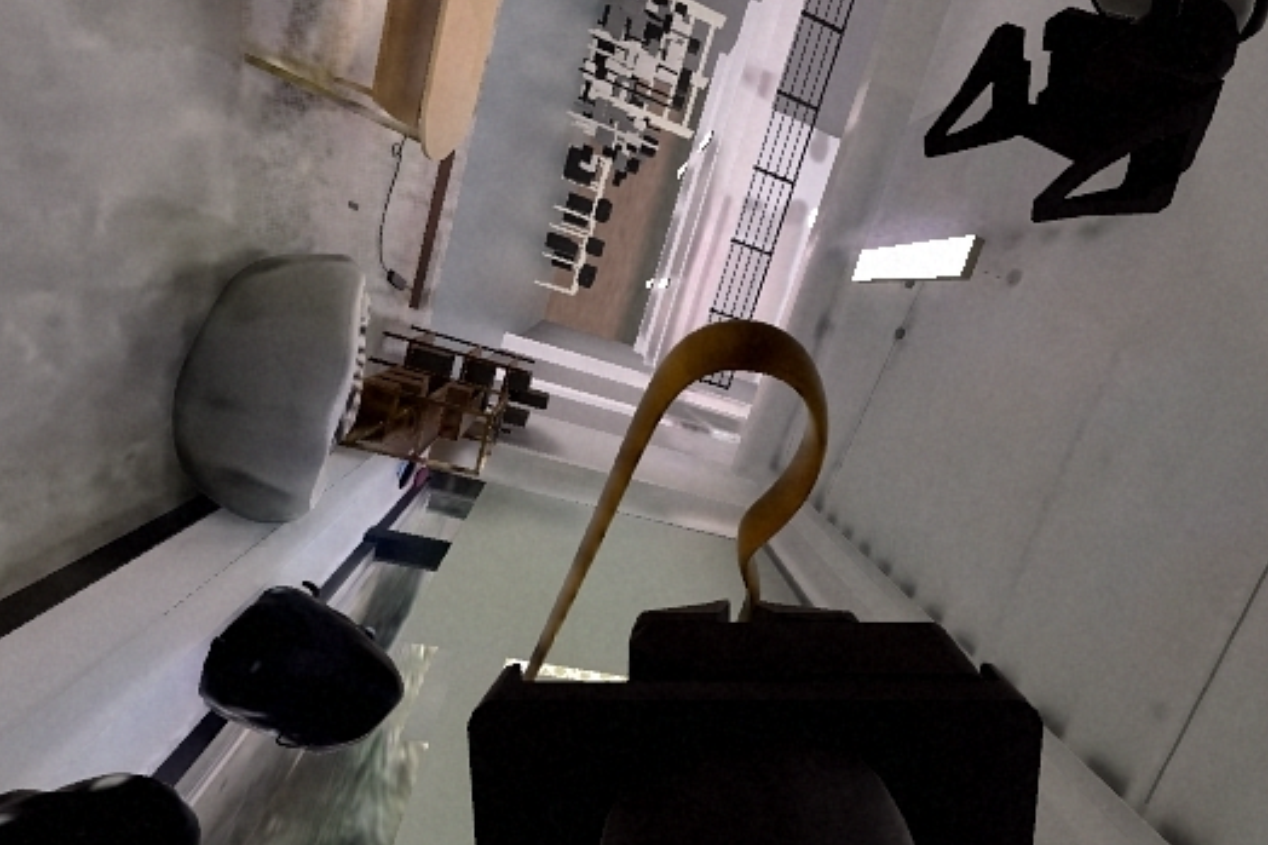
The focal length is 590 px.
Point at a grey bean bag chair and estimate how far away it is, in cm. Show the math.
Location: (279, 345)
Endpoints: (232, 513), (295, 254)
Size in pixels = √((295 - 232)² + (513 - 254)²) = 267 px
Actual size ≈ 81.5 cm
Depth = focal length × actual size / size in pixels = 590 × 81.5 / 267 = 180.1 cm
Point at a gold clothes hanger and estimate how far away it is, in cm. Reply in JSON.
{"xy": [761, 526], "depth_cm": 14.8}
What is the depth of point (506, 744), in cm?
10.4
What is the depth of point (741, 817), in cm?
8.3
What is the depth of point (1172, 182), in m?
0.310
